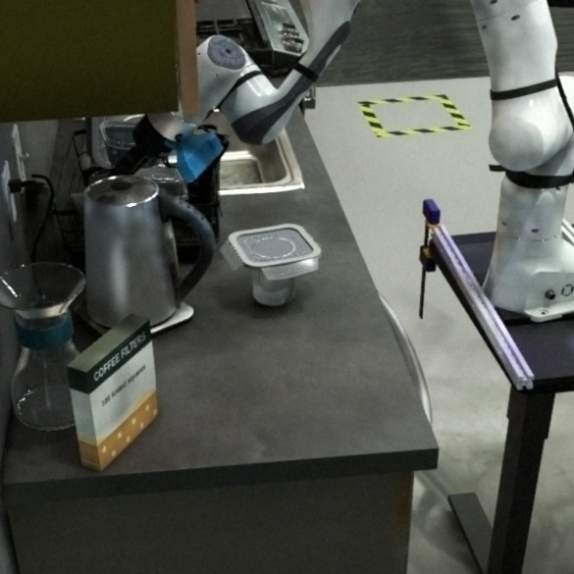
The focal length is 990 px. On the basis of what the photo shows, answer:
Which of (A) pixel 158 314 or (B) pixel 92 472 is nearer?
(B) pixel 92 472

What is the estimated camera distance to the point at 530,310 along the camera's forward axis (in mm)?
1789

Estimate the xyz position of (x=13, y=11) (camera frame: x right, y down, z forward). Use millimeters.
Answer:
(-279, -281, 1009)

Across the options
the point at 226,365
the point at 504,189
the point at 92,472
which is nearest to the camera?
the point at 92,472

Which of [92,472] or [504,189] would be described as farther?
[504,189]

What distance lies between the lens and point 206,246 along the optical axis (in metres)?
1.60

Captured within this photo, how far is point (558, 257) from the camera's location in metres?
1.77

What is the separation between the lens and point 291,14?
10.342 feet

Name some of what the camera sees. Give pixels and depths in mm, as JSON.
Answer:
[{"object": "silver metal kettle", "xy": [144, 257], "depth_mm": 1564}, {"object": "glass coffee carafe", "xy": [26, 291], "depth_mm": 1399}]

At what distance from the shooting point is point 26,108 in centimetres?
106.0

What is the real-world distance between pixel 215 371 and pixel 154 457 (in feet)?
0.73

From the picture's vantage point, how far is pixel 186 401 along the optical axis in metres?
1.48

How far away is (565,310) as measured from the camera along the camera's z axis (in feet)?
5.88

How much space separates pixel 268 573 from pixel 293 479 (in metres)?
0.20

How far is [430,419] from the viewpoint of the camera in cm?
158.4

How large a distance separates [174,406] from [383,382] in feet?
1.05

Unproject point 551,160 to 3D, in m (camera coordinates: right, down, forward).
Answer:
(0.448, -0.214, 1.721)

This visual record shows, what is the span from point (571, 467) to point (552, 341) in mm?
1044
